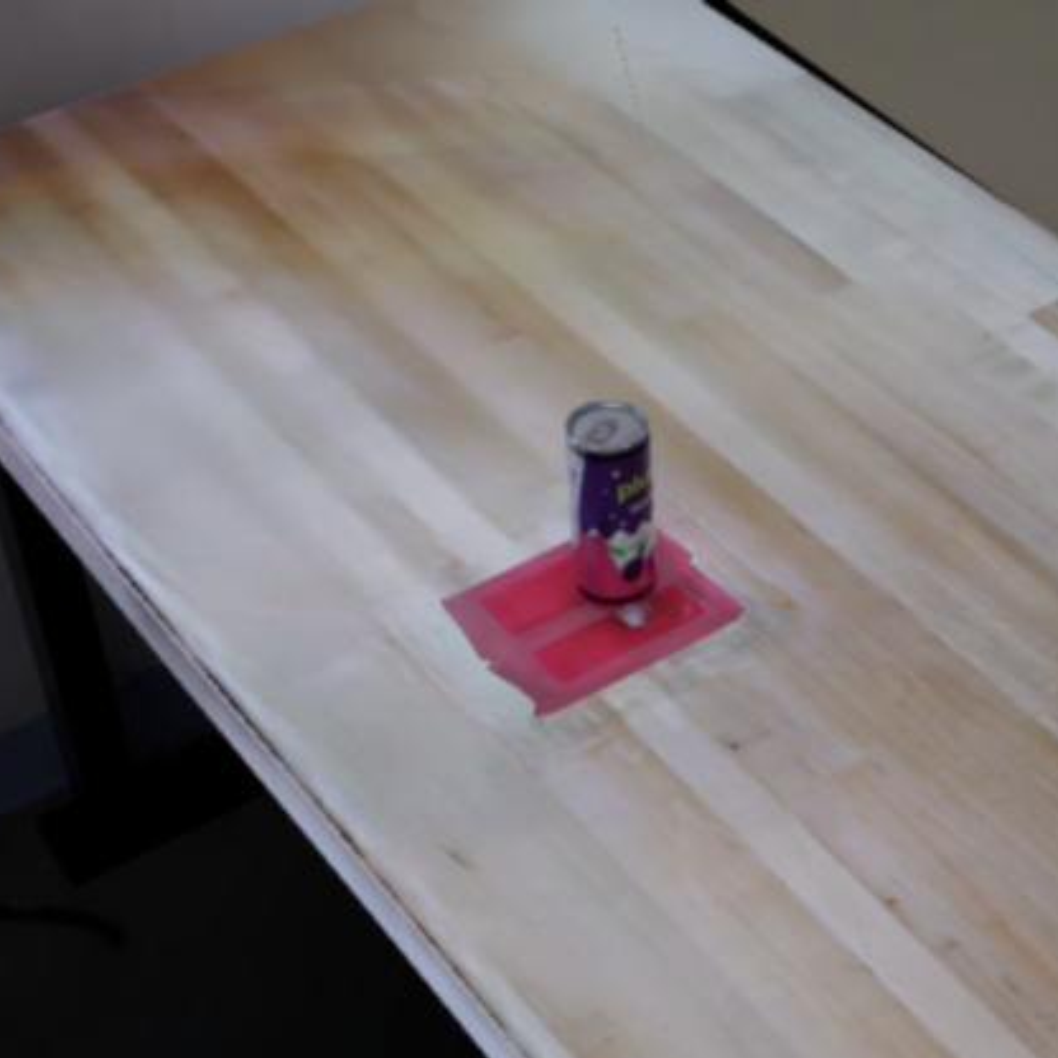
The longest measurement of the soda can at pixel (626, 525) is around fourteen centimetres.
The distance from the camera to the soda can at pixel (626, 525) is one hundred fifty-one centimetres.
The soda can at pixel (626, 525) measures five centimetres across.
